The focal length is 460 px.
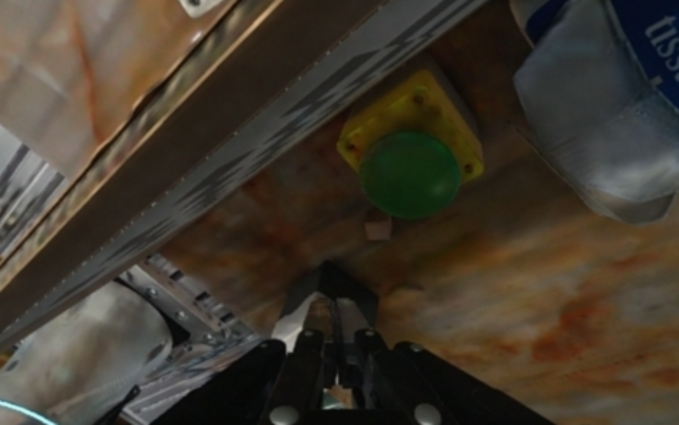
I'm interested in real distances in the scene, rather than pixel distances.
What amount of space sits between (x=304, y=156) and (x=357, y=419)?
1.012 ft

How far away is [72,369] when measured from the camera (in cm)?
43.5

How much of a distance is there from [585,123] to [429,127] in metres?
0.083

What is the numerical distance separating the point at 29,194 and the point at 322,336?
1.538 ft

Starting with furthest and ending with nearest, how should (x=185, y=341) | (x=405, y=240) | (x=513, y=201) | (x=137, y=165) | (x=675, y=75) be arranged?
1. (x=185, y=341)
2. (x=405, y=240)
3. (x=513, y=201)
4. (x=675, y=75)
5. (x=137, y=165)

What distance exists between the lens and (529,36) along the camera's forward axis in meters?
0.240

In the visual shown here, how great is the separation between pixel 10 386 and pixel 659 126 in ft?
1.761

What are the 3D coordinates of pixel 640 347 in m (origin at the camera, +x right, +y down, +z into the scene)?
(0.284, 0.129, 0.450)

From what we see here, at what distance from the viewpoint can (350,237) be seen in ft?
1.424

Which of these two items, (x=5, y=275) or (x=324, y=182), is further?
(x=324, y=182)

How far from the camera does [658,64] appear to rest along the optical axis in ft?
0.755

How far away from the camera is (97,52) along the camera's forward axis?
1.207ft

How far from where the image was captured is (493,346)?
485 mm

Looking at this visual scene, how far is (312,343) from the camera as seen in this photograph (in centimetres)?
14.9

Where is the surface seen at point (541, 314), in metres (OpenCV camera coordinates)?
(0.191, 0.098, 0.447)

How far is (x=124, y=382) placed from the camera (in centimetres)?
48.2

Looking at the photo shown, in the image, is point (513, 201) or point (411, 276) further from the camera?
point (411, 276)
